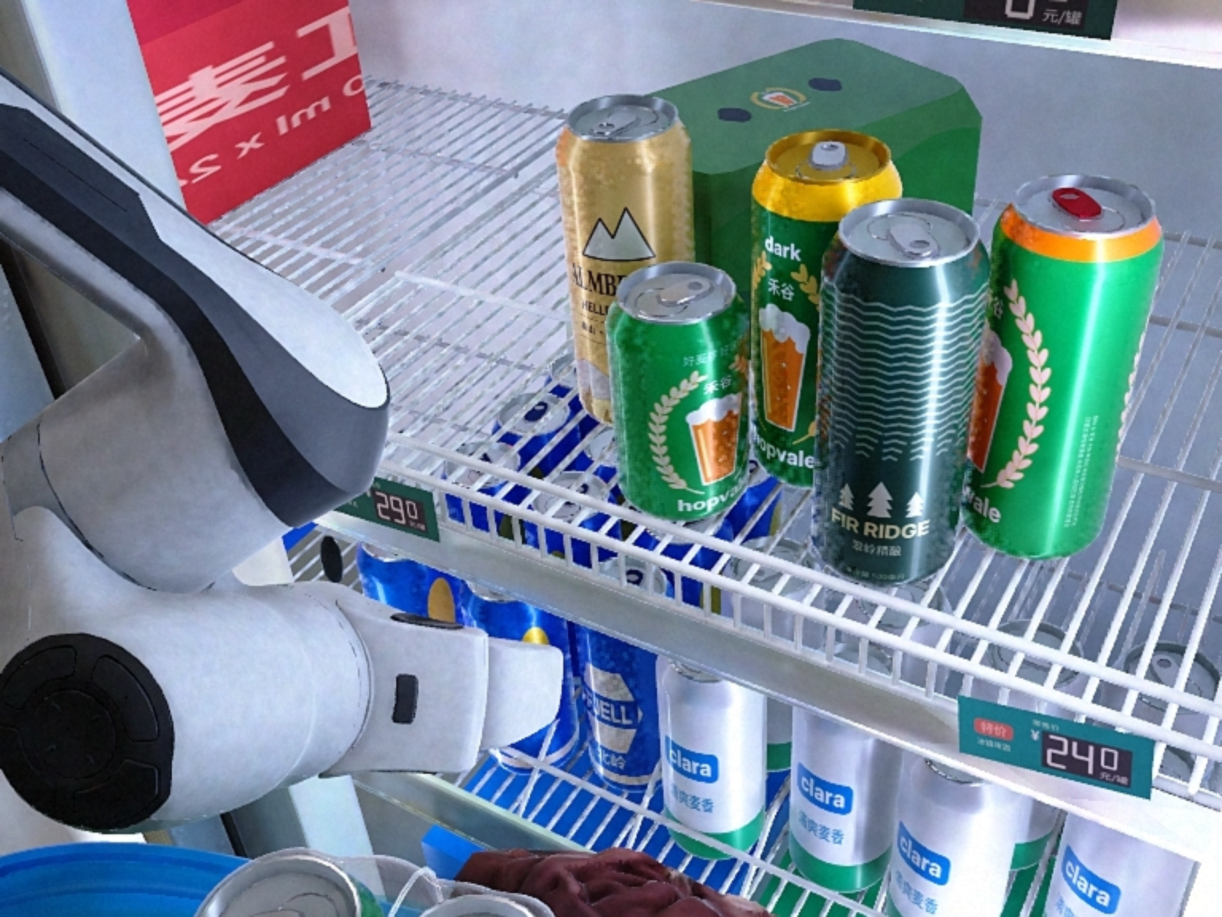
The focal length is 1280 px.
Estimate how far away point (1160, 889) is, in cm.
66.5
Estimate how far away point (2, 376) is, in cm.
62.8
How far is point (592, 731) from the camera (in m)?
0.849
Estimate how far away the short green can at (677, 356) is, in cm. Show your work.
Real size ≈ 12.4 cm
Edges: (677, 261), (677, 521)
Apparent size = 521 − 261 = 260 px
Distance from the camera = focal length × real size ÷ apparent size = 1280 × 12.4 ÷ 260 = 61.0 cm
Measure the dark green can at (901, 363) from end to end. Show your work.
Real size ≈ 16.9 cm
Edges: (891, 587), (909, 197)
Apparent size = √((909 − 891)² + (587 − 197)²) = 390 px
